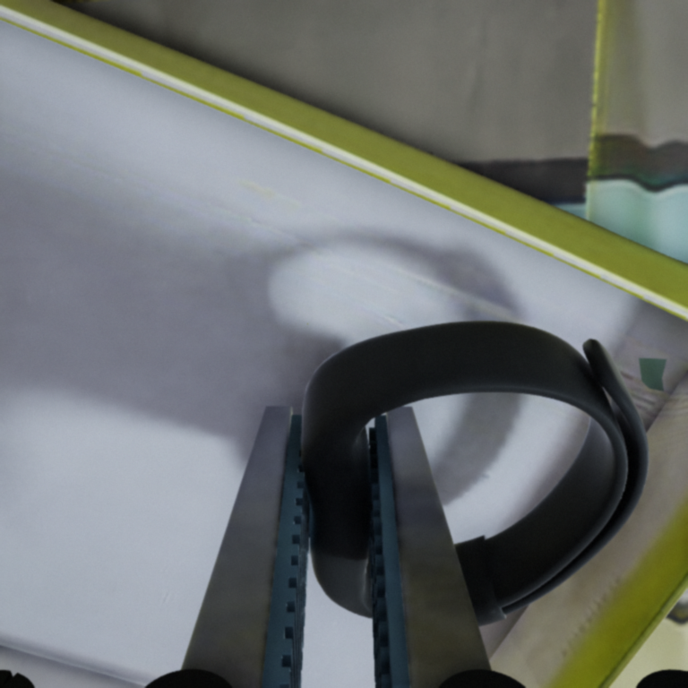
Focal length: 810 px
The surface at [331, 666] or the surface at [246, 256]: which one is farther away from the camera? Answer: the surface at [331, 666]
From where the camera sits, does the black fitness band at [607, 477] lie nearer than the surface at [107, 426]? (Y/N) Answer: Y
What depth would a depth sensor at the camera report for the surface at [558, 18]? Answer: 13.6 cm
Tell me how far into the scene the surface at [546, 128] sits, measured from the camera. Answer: 14.4 cm
